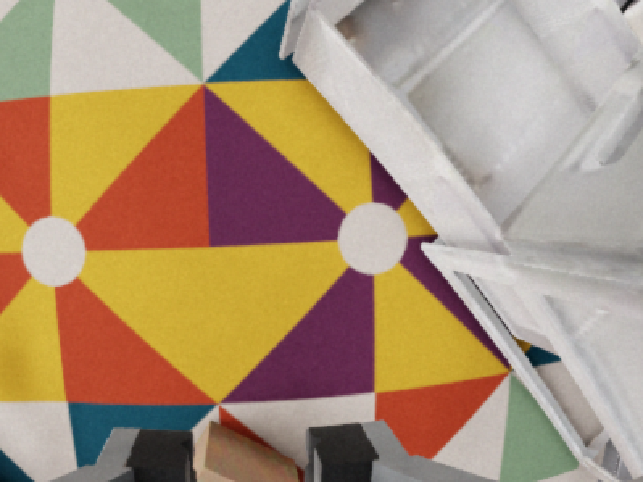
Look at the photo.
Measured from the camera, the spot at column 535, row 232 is 16.8 centimetres away.
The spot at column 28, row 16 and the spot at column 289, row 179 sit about 19.7 centimetres from each other.
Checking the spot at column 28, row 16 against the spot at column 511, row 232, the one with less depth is the spot at column 511, row 232.
